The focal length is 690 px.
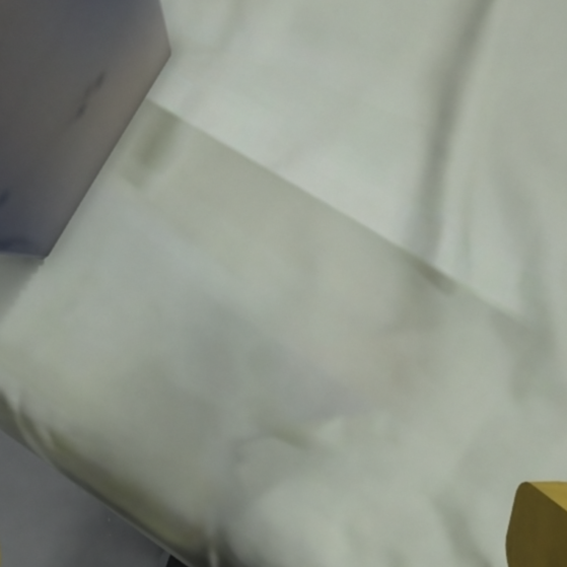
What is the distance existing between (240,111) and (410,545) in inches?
9.78

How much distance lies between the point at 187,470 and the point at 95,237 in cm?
13.6

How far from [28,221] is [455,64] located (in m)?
0.24

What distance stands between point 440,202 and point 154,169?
0.15 m

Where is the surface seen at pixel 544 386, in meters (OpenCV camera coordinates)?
(0.134, 0.055, 0.373)

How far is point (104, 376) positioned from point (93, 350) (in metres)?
0.02

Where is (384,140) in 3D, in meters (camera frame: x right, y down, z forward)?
(0.053, -0.075, 0.375)

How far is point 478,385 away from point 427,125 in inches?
5.51

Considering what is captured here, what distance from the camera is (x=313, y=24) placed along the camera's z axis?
37.7cm

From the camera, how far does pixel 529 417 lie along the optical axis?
37.2 centimetres

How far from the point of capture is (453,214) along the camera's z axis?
14.73 inches

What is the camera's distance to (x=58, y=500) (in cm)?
80.7

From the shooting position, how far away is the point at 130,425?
365 mm

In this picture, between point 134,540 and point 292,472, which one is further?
point 134,540

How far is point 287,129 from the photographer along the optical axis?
0.37 meters

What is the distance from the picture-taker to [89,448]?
1.200 ft

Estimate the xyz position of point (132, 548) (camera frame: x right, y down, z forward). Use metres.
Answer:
(-0.184, 0.323, 0.808)

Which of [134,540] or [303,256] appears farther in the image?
[134,540]

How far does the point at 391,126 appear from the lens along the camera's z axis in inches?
14.77

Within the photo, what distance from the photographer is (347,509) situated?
0.37 meters

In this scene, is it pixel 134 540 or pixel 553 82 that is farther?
pixel 134 540
